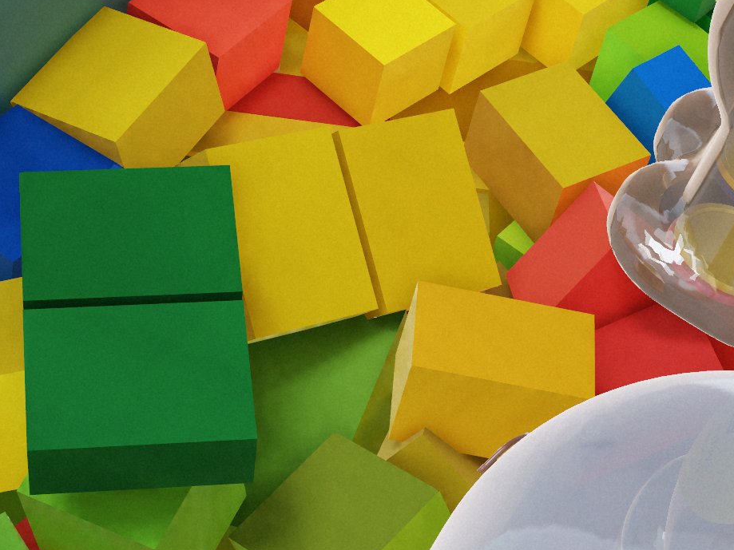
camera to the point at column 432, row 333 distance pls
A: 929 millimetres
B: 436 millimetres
B
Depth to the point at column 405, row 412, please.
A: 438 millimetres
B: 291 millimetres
A
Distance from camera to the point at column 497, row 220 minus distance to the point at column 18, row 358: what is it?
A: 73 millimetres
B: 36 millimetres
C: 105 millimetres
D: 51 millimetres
C
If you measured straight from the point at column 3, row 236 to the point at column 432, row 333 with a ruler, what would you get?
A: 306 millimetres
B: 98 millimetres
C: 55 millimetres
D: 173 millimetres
B
